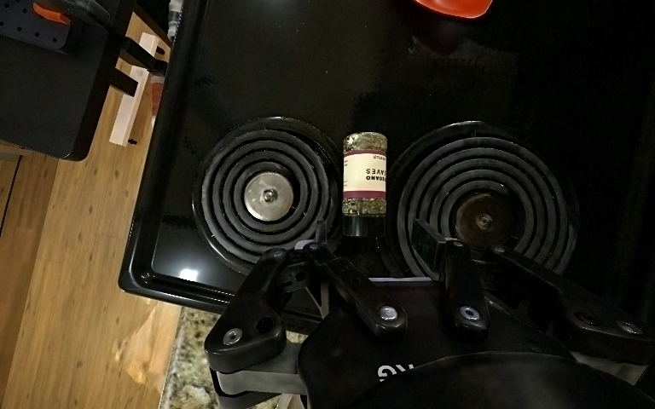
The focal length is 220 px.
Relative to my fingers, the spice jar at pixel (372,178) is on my right.
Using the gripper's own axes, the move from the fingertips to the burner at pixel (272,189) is 9.1 centimetres left, 1.2 centimetres up and 7.3 centimetres forward.
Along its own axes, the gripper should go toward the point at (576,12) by 25.6 centimetres right and 20.2 centimetres up.
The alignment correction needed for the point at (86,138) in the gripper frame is 38.1 centimetres left and 6.2 centimetres up.
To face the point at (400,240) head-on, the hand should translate 4.8 centimetres right and 4.0 centimetres down.
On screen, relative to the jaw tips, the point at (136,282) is lower.
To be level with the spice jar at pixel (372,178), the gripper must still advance 4.7 centimetres.
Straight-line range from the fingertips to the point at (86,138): 42.4 centimetres.
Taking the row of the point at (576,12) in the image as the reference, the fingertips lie below it.
